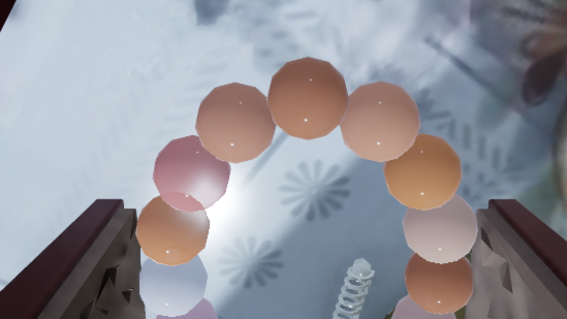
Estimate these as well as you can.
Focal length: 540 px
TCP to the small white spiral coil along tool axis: 0.05m
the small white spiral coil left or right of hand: right
